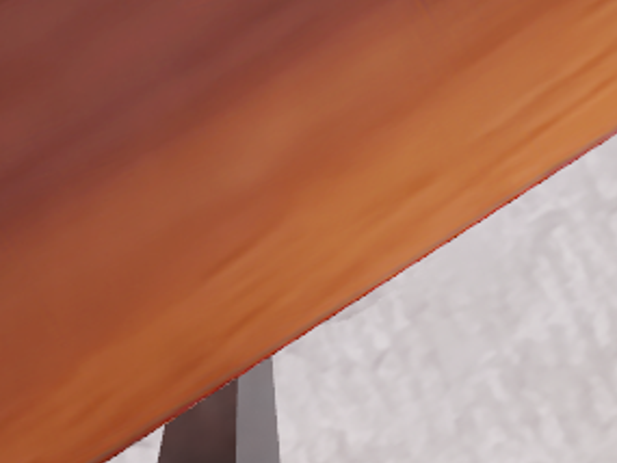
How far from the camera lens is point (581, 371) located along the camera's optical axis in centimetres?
122.6

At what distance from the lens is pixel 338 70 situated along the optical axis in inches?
11.41

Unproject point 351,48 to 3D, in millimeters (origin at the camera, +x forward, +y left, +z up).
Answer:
(289, -9, 38)

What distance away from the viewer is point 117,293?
0.29 metres

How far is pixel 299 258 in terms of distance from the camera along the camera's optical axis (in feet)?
0.96

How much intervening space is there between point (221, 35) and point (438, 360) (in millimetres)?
954

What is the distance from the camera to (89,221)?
0.29 m

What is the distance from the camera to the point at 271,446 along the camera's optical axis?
0.84 meters

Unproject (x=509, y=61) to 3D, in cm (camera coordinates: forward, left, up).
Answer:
(29.1, -4.2, 3.6)

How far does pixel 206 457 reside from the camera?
28.75 inches

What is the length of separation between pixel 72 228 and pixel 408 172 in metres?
0.07

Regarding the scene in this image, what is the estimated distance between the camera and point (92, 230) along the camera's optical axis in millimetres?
292

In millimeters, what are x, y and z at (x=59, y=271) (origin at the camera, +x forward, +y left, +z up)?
(293, 52, -8)

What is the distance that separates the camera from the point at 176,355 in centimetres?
29.6
